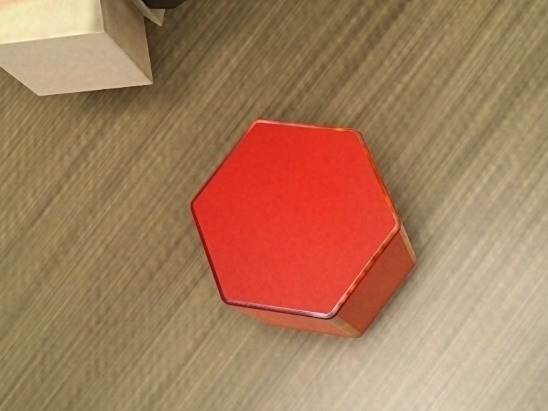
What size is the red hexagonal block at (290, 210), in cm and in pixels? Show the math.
Real size ≈ 5.1 cm
Edges: (254, 121), (342, 336)
Size in the image = √((342 - 254)² + (336 - 121)²) = 232 px
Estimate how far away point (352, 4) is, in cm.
22.5
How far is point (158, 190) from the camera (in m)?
0.225
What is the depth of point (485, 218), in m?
0.203
